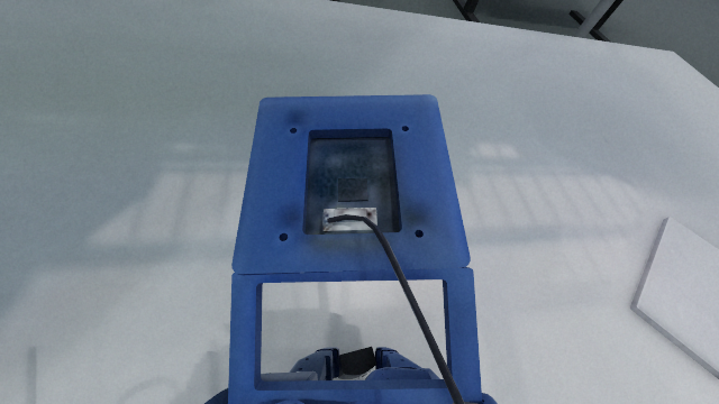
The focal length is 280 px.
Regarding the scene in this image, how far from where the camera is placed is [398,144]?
69 mm

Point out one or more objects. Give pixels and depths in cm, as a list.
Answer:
- black toy brick (365, 363): 12.8 cm

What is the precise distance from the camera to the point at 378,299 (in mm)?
194

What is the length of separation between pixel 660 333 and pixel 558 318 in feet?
0.281

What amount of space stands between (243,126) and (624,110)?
50.5 cm

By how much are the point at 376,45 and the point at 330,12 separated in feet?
0.301

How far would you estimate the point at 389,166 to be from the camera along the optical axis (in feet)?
0.233

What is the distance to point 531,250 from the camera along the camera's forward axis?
0.239 meters

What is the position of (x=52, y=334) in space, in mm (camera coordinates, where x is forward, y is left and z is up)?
(153, 166, -72)

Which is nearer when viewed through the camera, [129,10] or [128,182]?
[128,182]

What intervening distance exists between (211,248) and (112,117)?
0.507ft

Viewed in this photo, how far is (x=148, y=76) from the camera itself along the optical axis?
270 millimetres

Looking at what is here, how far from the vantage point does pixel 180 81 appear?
274 mm

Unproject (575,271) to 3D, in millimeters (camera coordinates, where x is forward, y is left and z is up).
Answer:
(236, -181, -58)

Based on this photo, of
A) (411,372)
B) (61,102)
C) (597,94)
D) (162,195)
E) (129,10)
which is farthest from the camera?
(597,94)

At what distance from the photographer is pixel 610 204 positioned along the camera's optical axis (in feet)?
0.945

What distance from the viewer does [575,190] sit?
291 mm

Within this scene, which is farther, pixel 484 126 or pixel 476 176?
pixel 484 126
